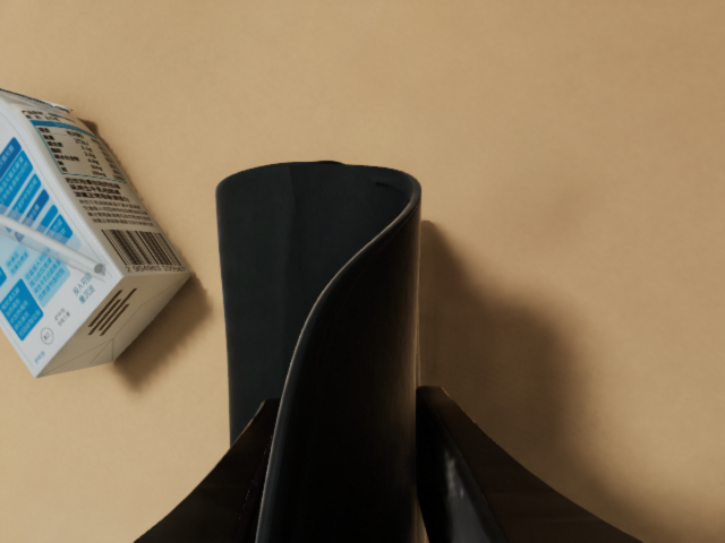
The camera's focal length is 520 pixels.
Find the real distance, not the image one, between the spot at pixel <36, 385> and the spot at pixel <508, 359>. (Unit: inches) approx. 9.0 in
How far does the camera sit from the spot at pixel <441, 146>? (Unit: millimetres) approx. 183 mm
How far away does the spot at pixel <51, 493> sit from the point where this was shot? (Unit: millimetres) approx. 260 mm
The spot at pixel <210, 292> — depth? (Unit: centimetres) approx. 22.0 cm
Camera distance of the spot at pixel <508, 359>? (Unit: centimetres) approx. 17.9 cm
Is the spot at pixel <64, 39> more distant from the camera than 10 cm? yes
